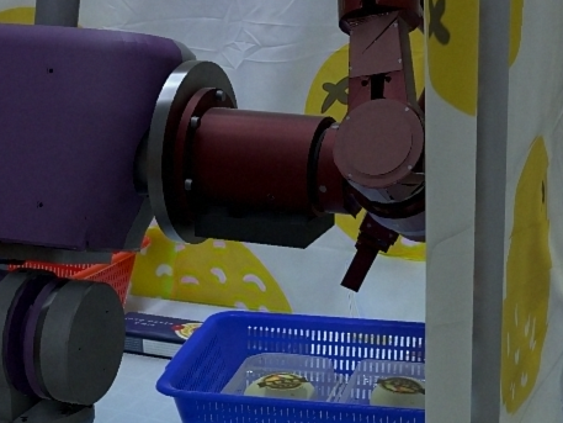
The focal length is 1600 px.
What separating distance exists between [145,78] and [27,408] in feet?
1.170

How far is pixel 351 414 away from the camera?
1.735m

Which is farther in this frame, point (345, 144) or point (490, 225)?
point (345, 144)

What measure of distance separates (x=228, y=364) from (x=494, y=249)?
0.884 metres

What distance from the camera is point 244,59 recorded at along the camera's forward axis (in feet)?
7.243

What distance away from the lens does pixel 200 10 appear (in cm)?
222.4

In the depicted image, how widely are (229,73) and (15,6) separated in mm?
340

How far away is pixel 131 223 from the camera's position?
1.553m

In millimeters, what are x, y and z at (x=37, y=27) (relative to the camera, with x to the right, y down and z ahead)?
(-230, -173, 1509)

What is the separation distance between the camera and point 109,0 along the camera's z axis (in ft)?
7.443

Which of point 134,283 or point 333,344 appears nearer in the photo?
point 333,344

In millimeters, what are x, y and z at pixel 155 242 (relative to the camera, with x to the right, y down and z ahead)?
(-185, 45, 2353)

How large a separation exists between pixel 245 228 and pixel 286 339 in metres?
0.515

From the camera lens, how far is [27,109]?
1.503 metres

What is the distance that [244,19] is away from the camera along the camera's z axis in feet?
7.204

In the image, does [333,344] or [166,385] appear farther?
[333,344]

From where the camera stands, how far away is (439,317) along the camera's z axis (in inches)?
52.71
